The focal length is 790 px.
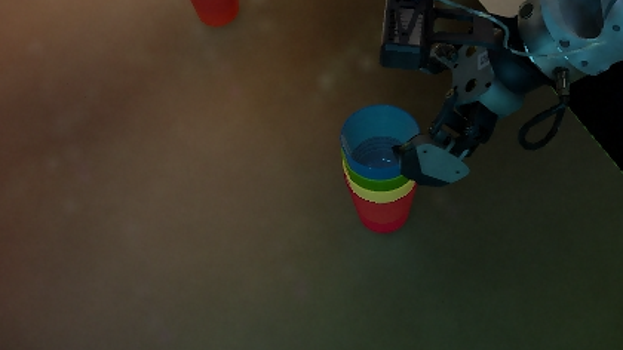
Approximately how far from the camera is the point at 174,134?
3.208ft

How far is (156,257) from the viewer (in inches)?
34.84

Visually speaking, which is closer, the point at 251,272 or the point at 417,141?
the point at 417,141

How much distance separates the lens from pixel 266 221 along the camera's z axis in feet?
2.94

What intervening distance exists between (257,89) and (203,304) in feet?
0.97

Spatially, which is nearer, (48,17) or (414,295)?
(414,295)

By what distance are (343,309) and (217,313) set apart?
13.3 cm

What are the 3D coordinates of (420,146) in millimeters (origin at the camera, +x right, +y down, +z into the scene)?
(90, -24, 657)

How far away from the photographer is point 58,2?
44.42 inches

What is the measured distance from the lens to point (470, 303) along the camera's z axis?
2.688ft

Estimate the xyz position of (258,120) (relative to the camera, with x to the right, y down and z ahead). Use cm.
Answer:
(-6.5, -6.7, 97.7)

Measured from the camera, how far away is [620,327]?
79.0 centimetres

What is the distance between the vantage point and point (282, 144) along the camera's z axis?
37.53 inches

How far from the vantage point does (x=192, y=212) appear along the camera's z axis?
91.2 centimetres

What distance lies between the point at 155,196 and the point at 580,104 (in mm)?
873

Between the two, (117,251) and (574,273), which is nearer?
(574,273)

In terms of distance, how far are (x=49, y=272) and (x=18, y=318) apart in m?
0.06
